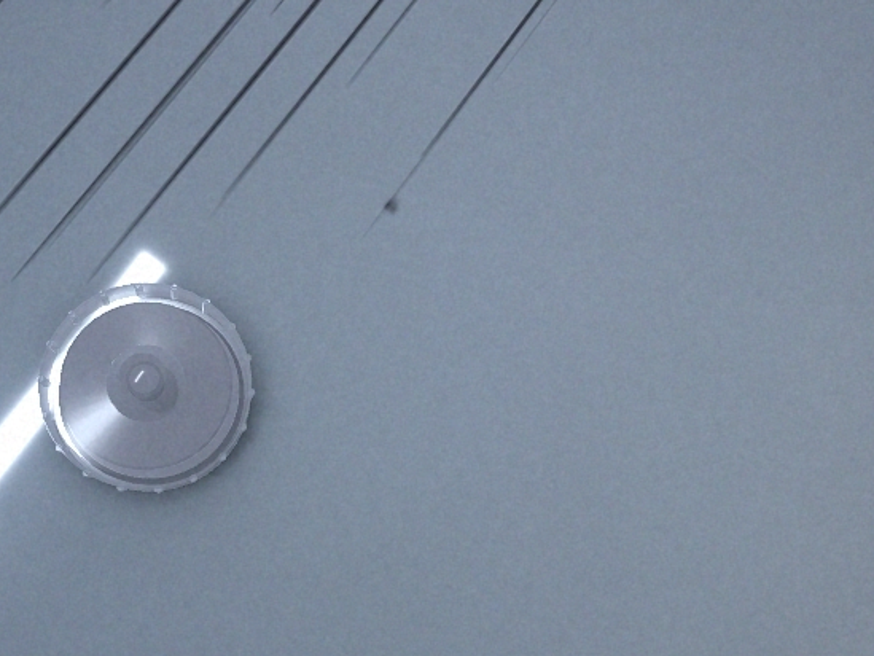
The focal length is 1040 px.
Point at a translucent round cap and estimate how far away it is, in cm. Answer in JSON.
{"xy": [183, 370], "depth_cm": 14.9}
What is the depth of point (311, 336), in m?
0.169
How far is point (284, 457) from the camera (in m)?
0.166
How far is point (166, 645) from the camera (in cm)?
15.9
